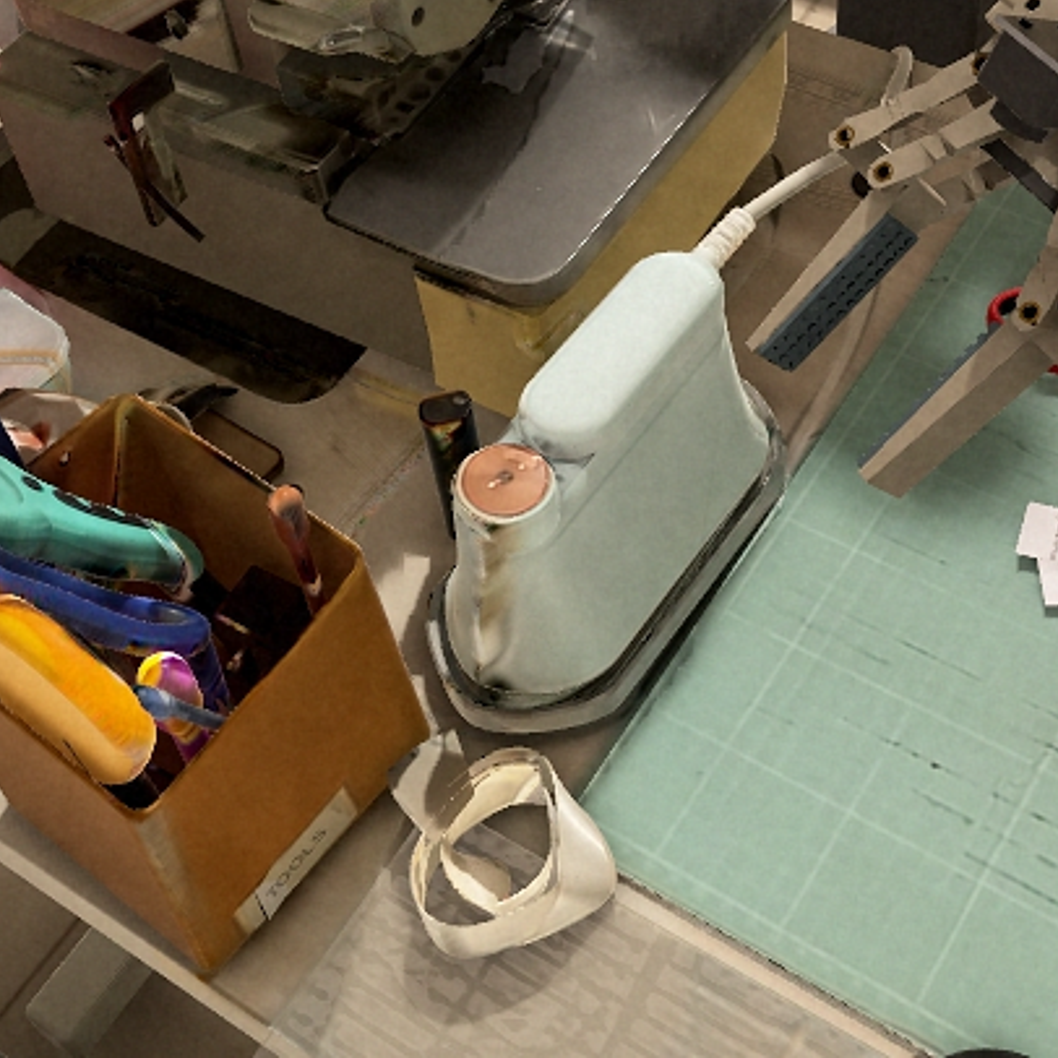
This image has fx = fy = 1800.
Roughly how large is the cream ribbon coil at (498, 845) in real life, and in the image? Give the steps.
Physical span ≈ 8.5 cm
Edge pixels: (449, 730), (538, 937)
Span in the image = √((538 − 449)² + (937 − 730)²) = 225 px
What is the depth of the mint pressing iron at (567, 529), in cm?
66.7
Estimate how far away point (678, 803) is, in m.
0.649
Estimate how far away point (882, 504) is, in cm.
72.6
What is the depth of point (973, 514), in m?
0.718
